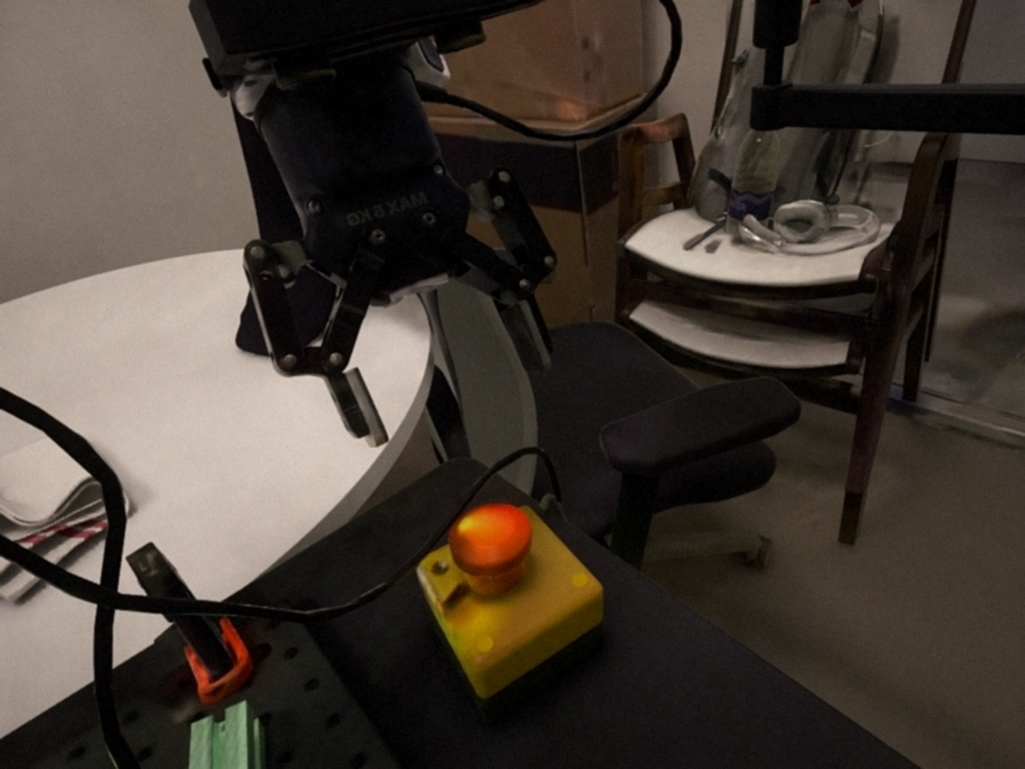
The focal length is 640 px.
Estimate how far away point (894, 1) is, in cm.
122.2
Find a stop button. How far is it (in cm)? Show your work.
Pixel: (528, 594)
Edge pixels: (442, 645), (572, 553)
Size in the image = √((572 - 442)² + (645 - 553)²) = 159 px
True size ≈ 8.2 cm
Distance from the camera = focal length · true size / size in the image = 640 · 8.2 / 159 = 33.0 cm
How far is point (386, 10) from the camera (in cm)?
21.7
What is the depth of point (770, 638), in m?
1.178
